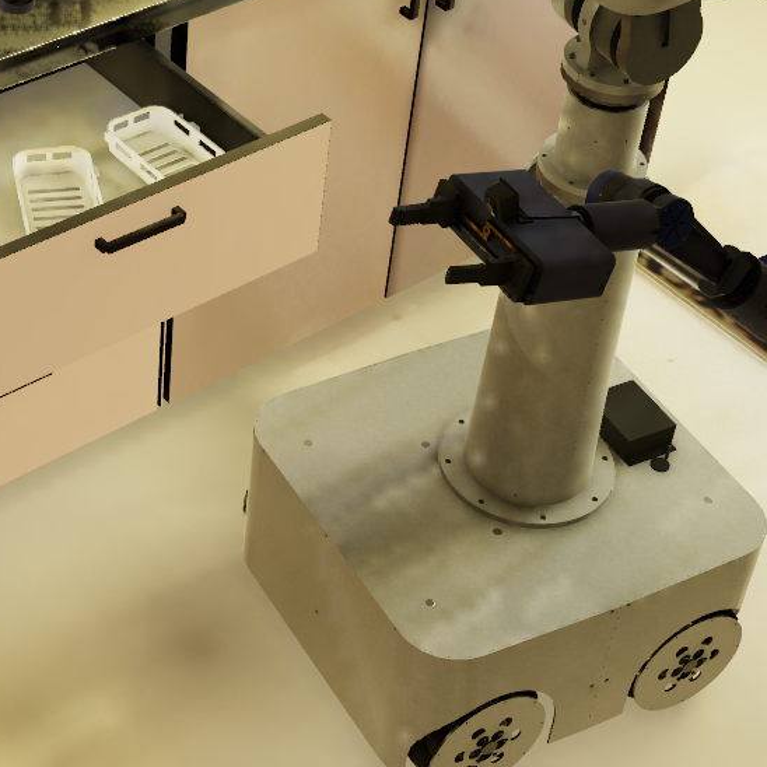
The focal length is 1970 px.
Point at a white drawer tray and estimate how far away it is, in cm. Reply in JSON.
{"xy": [140, 139], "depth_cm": 275.2}
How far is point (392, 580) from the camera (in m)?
2.612
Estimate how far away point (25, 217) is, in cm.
254.1
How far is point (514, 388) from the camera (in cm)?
260.7
